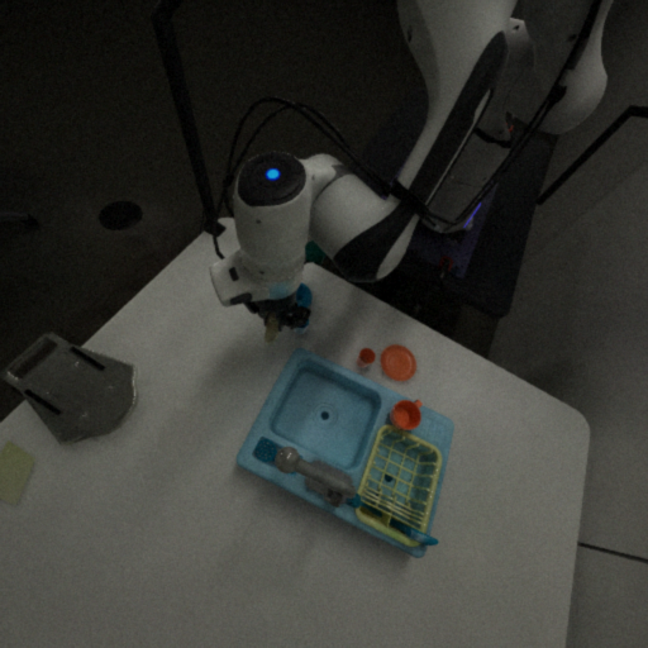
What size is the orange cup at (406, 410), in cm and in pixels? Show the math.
Physical size ≈ 6.2 cm
Edge pixels: (406, 399), (406, 429)
Apparent size = 429 - 399 = 30 px
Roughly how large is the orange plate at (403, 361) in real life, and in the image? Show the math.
Physical size ≈ 10.1 cm
Edge pixels: (384, 349), (412, 377)
Apparent size = √((412 - 384)² + (377 - 349)²) = 40 px
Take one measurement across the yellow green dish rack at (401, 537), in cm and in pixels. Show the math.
Physical size ≈ 14.2 cm
Edge pixels: (363, 473), (434, 496)
Apparent size = √((434 - 363)² + (496 - 473)²) = 75 px
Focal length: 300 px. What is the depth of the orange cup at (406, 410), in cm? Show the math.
Distance from the camera = focal length × physical size / apparent size = 300 × 6.2 / 30 = 62.0 cm
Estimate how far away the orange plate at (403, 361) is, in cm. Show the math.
Distance from the camera = focal length × physical size / apparent size = 300 × 10.1 / 40 = 75.8 cm
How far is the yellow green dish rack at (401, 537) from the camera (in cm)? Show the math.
Distance from the camera = focal length × physical size / apparent size = 300 × 14.2 / 75 = 56.8 cm
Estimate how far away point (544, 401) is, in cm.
80.5
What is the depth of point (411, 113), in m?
1.122
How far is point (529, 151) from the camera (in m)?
1.121
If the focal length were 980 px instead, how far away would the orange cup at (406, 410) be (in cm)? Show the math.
Distance from the camera = focal length × physical size / apparent size = 980 × 6.2 / 30 = 202.5 cm
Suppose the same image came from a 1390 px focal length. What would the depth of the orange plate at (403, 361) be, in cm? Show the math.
Distance from the camera = focal length × physical size / apparent size = 1390 × 10.1 / 40 = 351.0 cm
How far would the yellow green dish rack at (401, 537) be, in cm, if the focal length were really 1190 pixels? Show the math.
Distance from the camera = focal length × physical size / apparent size = 1190 × 14.2 / 75 = 225.3 cm
